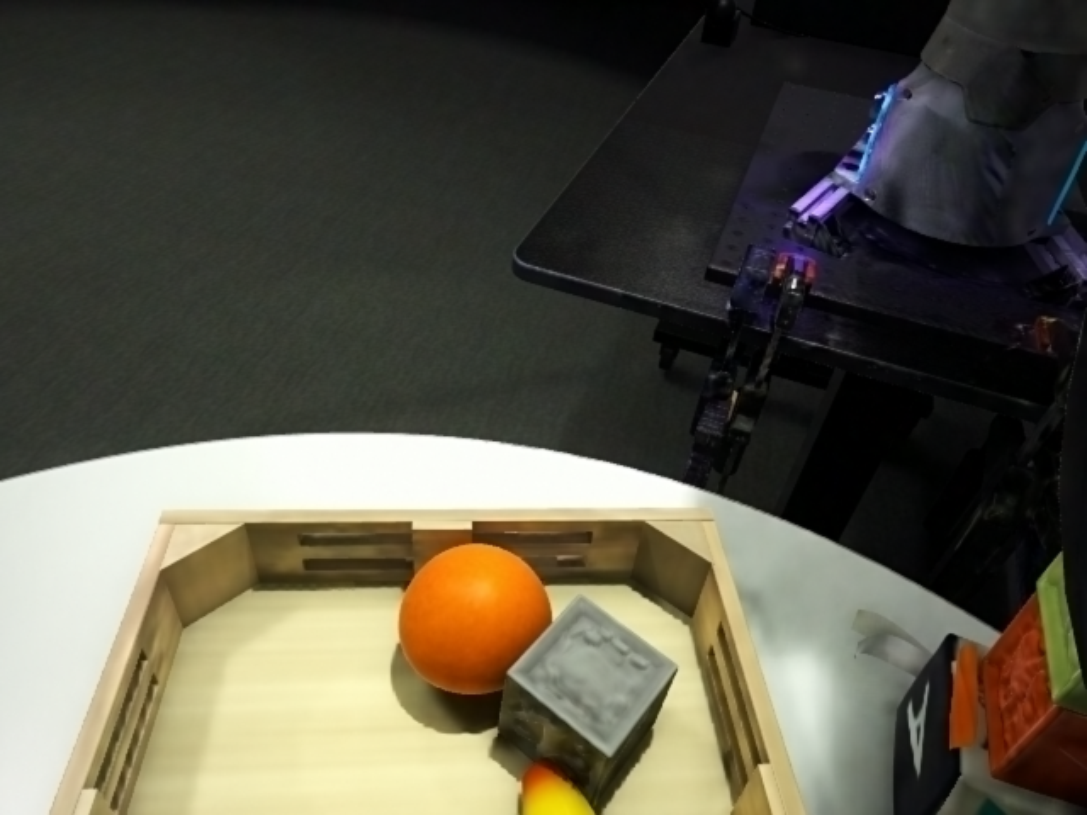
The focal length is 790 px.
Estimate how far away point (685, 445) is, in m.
1.632
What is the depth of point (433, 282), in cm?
202.4
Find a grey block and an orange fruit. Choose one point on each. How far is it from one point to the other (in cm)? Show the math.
Grey block: pixel (554, 698), depth ~ 32.9 cm
Orange fruit: pixel (452, 617), depth ~ 34.4 cm
Offset in the image plane ~ 5.4 cm
Depth offset = 34.4 - 32.9 = 1.5 cm
Distance = sqrt(offset in the image plane**2 + depth offset**2) = sqrt(5.4**2 + 1.5**2) = 5.6 cm
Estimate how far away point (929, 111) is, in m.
0.588
